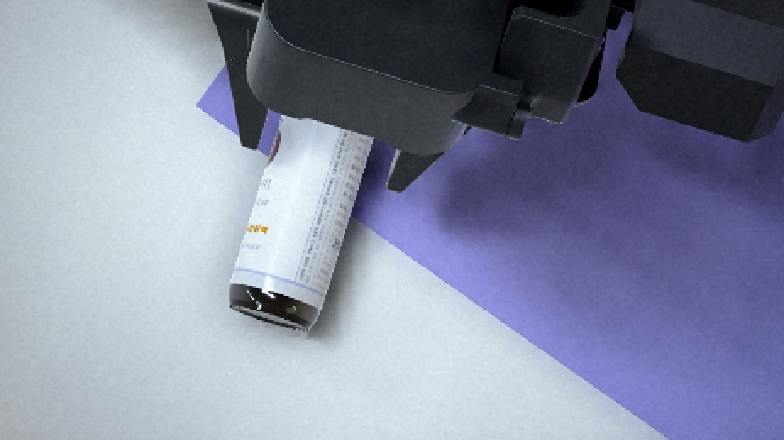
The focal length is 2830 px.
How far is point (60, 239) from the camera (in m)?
0.721
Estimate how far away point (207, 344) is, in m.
0.720
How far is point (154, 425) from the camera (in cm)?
71.4
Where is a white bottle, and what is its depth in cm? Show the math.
Position in the image: (281, 246)
Edges: (252, 209), (343, 237)
Size in the image = sqrt((343 - 252)**2 + (237 - 209)**2) = 95 px
True size ~ 2.4 cm
Distance from the camera = focal length * true size / size in the image = 2830 * 2.4 / 95 = 71.5 cm
